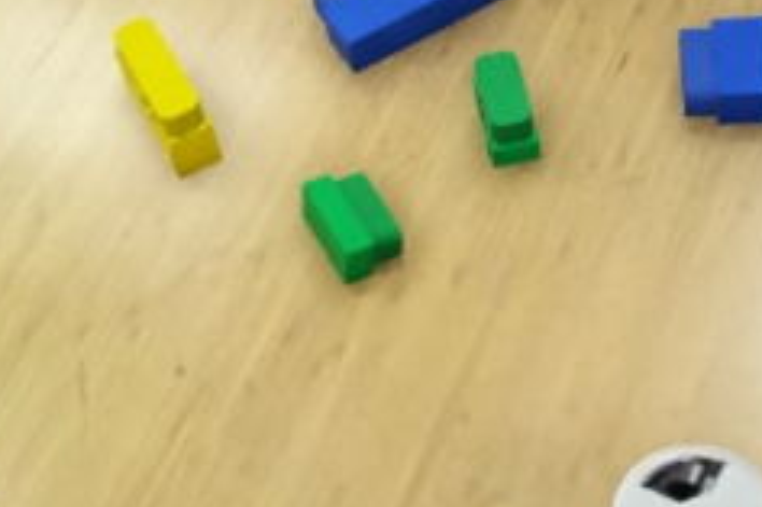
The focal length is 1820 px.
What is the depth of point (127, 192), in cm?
119.5
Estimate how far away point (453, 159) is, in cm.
117.2
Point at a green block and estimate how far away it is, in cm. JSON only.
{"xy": [343, 227], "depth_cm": 111.1}
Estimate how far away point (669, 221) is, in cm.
111.8
